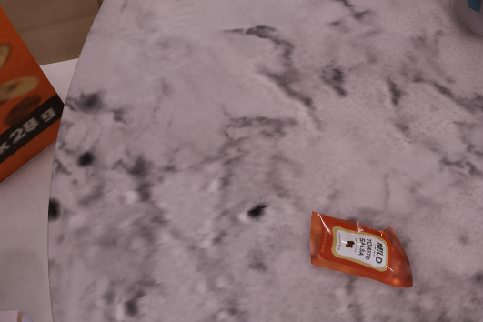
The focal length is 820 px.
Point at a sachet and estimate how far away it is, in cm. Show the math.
Location: (394, 266)
Endpoints: (310, 240), (408, 259)
Span in the image = √((408 − 310)² + (259 − 240)²) = 100 px
Actual span ≈ 6.7 cm
Depth = focal length × actual span / span in the image = 820 × 6.7 / 100 = 54.9 cm
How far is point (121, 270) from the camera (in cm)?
56.0
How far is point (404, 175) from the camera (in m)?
0.577
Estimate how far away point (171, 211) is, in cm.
57.9
